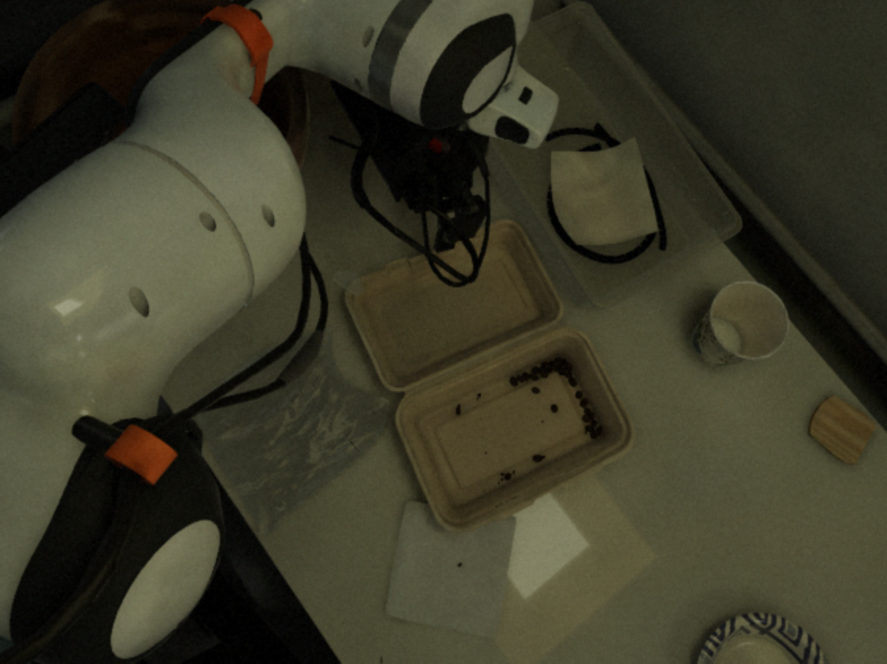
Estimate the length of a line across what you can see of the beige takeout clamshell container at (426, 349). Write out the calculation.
Actual size ≈ 22.5 cm
Edge pixels: (395, 416), (573, 328)
Size in the image = √((573 − 395)² + (416 − 328)²) = 199 px
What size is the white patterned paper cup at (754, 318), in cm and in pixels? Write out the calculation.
Actual size ≈ 11.7 cm
Edge pixels: (693, 331), (788, 312)
Size in the image = √((788 − 693)² + (331 − 312)²) = 97 px
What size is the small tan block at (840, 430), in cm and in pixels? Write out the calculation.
Actual size ≈ 7.0 cm
Edge pixels: (813, 413), (865, 445)
Size in the image = √((865 − 813)² + (445 − 413)²) = 61 px
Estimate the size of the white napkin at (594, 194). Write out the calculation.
Actual size ≈ 12.1 cm
Edge pixels: (553, 203), (648, 184)
Size in the image = √((648 − 553)² + (203 − 184)²) = 97 px
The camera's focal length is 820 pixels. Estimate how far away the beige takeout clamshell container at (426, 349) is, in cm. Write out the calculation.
Distance = focal length × actual size / size in the image = 820 × 22.5 / 199 = 92.7 cm
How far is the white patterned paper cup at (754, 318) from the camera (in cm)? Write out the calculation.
Distance = focal length × actual size / size in the image = 820 × 11.7 / 97 = 98.9 cm
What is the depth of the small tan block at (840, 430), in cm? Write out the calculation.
Distance = focal length × actual size / size in the image = 820 × 7.0 / 61 = 94.1 cm
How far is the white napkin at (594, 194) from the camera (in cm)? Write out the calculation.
Distance = focal length × actual size / size in the image = 820 × 12.1 / 97 = 102.3 cm
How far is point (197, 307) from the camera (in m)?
0.399
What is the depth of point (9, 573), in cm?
34.7
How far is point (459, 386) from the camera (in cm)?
92.2
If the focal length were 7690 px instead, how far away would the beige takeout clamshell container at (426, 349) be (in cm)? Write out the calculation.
Distance = focal length × actual size / size in the image = 7690 × 22.5 / 199 = 869.5 cm
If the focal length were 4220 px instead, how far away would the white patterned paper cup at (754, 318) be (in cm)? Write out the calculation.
Distance = focal length × actual size / size in the image = 4220 × 11.7 / 97 = 509.0 cm
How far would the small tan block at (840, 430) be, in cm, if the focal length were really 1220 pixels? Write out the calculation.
Distance = focal length × actual size / size in the image = 1220 × 7.0 / 61 = 140.0 cm
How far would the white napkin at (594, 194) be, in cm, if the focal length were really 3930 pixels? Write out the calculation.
Distance = focal length × actual size / size in the image = 3930 × 12.1 / 97 = 490.2 cm
